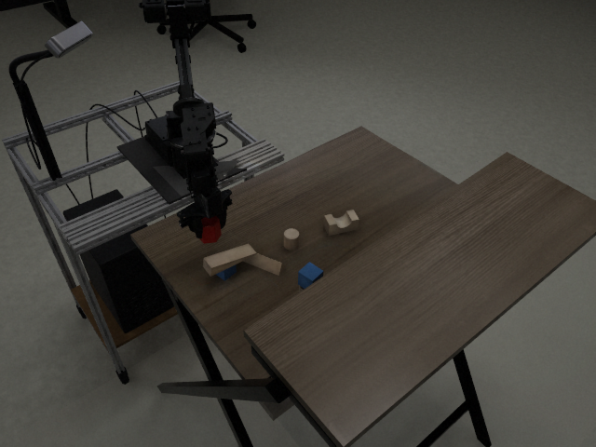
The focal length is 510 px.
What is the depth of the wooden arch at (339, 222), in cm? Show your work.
Real span ≈ 7.2 cm
Endpoints: (323, 226), (359, 218)
Apparent span = √((359 - 323)² + (226 - 218)²) = 37 px
Distance from the camera = focal length · real span / apparent span = 510 · 7.2 / 37 = 99.2 cm
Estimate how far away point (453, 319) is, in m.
0.688
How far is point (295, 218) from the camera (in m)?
1.023
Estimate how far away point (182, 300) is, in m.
0.871
